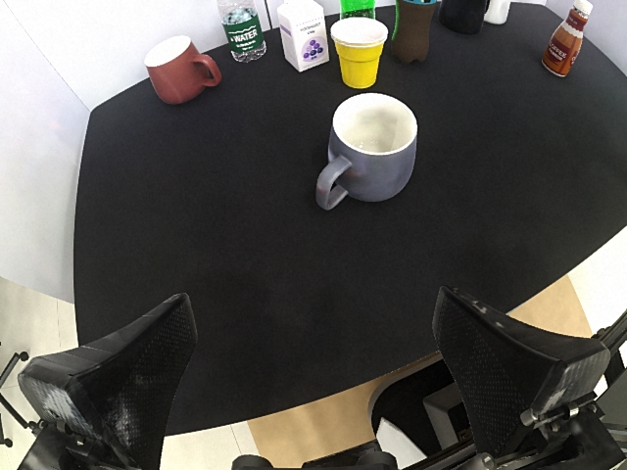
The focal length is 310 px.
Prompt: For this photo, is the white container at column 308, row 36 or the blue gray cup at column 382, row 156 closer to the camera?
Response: The blue gray cup sits closer.

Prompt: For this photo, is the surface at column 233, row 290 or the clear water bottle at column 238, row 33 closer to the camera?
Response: The surface at column 233, row 290 sits closer.

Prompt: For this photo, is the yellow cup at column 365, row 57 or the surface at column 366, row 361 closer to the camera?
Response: The surface at column 366, row 361 sits closer.

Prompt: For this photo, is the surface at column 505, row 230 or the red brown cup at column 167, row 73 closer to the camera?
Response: The surface at column 505, row 230 sits closer.

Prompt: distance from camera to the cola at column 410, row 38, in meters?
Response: It's about 0.377 m away.

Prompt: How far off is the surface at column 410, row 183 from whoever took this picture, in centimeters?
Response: Around 34.0 cm.

